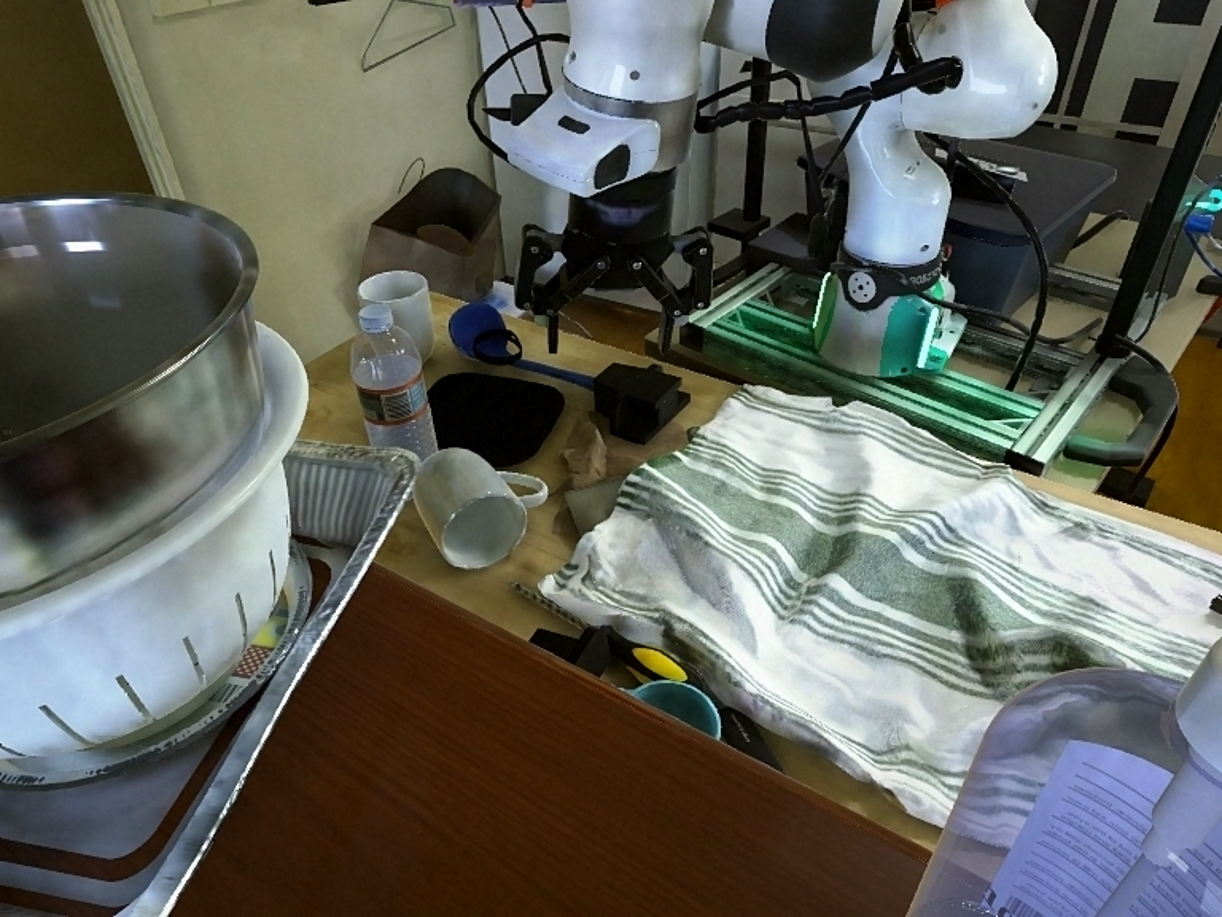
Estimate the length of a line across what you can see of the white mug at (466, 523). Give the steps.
True span ~ 9.3 cm
Edge pixels: (450, 563), (490, 466)
Span in pixels = sqrt((490 - 450)**2 + (563 - 466)**2) = 105 px
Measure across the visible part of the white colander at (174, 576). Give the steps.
True span ~ 18.5 cm
Edge pixels: (16, 757), (297, 436)
Span in pixels = sqrt((297 - 16)**2 + (757 - 436)**2) = 427 px
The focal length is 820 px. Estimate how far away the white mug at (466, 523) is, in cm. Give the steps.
Depth = focal length * true span / span in pixels = 820 * 9.3 / 105 = 72.6 cm
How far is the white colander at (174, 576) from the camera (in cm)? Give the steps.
Depth = focal length * true span / span in pixels = 820 * 18.5 / 427 = 35.5 cm
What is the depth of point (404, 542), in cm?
78.1
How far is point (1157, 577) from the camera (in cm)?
71.5
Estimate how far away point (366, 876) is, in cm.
37.8
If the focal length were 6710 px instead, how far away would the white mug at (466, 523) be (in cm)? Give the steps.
Depth = focal length * true span / span in pixels = 6710 * 9.3 / 105 = 594.3 cm
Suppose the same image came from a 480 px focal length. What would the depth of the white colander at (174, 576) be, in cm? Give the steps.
Depth = focal length * true span / span in pixels = 480 * 18.5 / 427 = 20.8 cm
